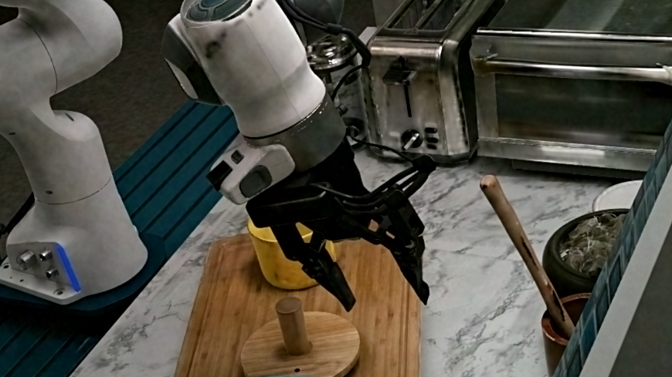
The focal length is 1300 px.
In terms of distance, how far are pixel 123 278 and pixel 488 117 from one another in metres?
0.559

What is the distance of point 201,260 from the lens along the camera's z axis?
5.989 feet

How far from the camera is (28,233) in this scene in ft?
5.886

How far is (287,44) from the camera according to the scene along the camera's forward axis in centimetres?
114.2

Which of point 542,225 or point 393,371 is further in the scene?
point 542,225

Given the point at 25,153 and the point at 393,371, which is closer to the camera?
the point at 393,371

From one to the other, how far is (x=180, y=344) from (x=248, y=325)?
0.096m

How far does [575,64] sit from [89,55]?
0.632m

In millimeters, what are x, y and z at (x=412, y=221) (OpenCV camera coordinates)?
(73, 32, 1246)

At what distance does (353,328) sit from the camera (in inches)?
61.44

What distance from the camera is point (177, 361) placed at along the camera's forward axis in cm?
163.3

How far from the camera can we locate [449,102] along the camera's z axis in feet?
6.131

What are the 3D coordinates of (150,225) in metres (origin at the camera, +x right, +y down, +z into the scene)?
(-0.296, 0.059, 2.063)

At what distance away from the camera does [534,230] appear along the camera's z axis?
1.753 meters

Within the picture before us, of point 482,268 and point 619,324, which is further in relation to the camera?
point 482,268

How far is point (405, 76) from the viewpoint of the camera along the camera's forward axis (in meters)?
1.843

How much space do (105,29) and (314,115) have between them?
605 millimetres
